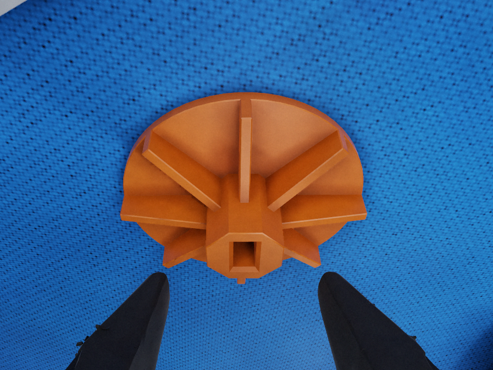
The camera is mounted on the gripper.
breadth of the impeller: 0.07 meters.
depth reading for the impeller: 0.14 meters.
